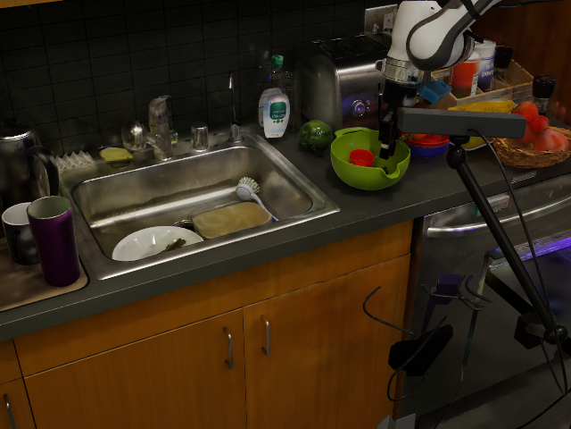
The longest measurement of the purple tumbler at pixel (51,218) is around 0.17 m.
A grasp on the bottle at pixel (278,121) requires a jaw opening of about 0.08 m.
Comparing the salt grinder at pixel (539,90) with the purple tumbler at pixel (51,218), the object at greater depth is the salt grinder.
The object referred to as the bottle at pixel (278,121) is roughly 0.20 m long.
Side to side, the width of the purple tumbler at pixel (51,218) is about 0.07 m.
